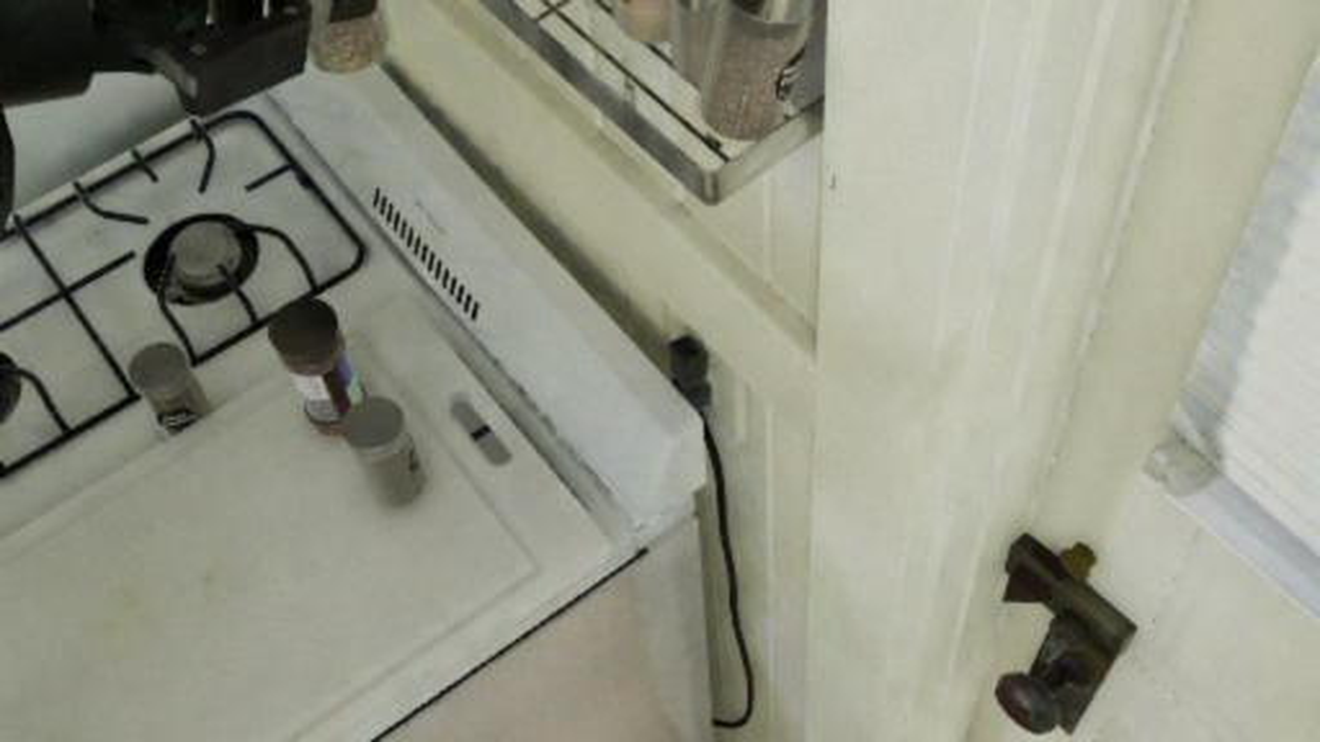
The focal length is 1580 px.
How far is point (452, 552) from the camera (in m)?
1.15
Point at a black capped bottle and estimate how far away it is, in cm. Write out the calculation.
Position in the image: (315, 387)
Opposite edges: (304, 399), (355, 376)
Span in pixels = sqrt((355 - 304)**2 + (399 - 376)**2) = 56 px
True span ~ 4.1 cm
Distance from the camera = focal length * true span / span in pixels = 1580 * 4.1 / 56 = 115.7 cm
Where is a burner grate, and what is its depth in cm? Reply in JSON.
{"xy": [194, 132], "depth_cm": 142.8}
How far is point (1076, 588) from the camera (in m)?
1.12
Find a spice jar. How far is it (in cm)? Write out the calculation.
Position in the image: (367, 436)
Opposite edges: (358, 464), (412, 440)
Span in pixels = sqrt((412 - 358)**2 + (464 - 440)**2) = 59 px
True span ~ 4.1 cm
Distance from the camera = focal length * true span / span in pixels = 1580 * 4.1 / 59 = 109.8 cm
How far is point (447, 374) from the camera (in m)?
1.23
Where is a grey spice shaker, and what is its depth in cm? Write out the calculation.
Position in the image: (184, 416)
Opposite edges: (154, 418), (206, 392)
Span in pixels = sqrt((206 - 154)**2 + (418 - 392)**2) = 58 px
True span ~ 4.3 cm
Distance from the camera = focal length * true span / span in pixels = 1580 * 4.3 / 58 = 117.1 cm
